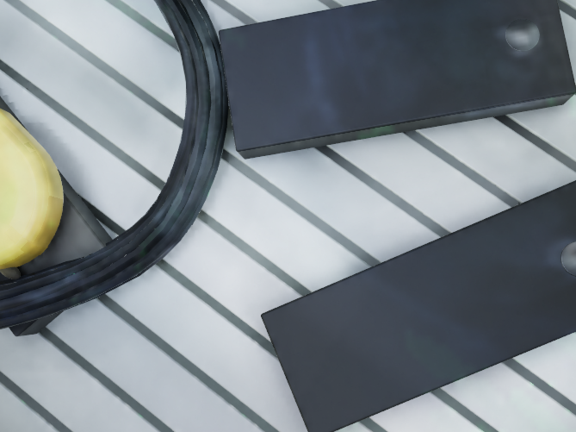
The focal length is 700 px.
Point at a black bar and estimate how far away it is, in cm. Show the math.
Position in the image: (503, 23)
Endpoints: (228, 96), (564, 34)
Size in pixels = √((564 - 228)² + (96 - 34)²) = 342 px
True size ≈ 15.1 cm
Depth = focal length · true size / size in pixels = 700 · 15.1 / 342 = 30.9 cm
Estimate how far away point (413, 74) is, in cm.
30.9
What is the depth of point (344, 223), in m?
0.327
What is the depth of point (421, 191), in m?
0.325
